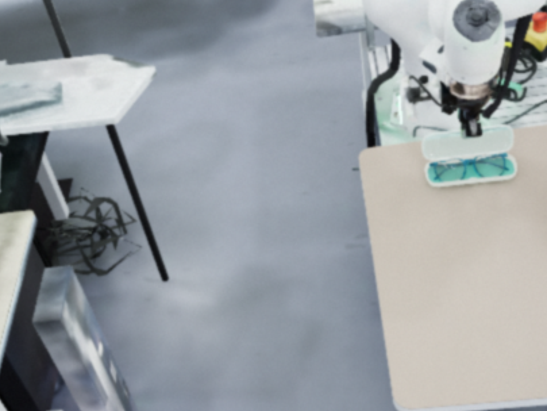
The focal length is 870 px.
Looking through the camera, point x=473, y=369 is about 1.4 m away.
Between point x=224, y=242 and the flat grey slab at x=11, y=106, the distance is 1.0 m.
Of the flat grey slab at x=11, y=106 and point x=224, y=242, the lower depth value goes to the flat grey slab at x=11, y=106.
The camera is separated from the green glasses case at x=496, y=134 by 1.7 m.
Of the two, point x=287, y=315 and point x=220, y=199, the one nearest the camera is point x=287, y=315.
